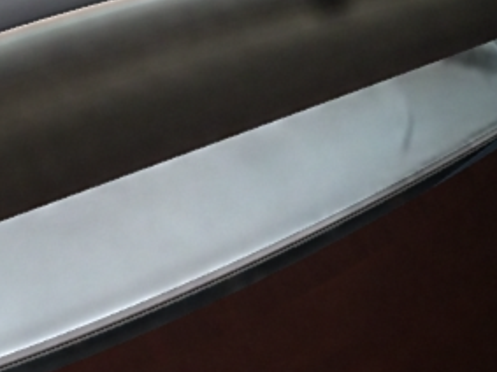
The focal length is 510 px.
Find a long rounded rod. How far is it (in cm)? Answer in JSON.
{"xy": [99, 86], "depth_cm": 8.5}
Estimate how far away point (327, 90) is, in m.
0.11
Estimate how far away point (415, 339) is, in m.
0.22
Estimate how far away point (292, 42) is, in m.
0.10
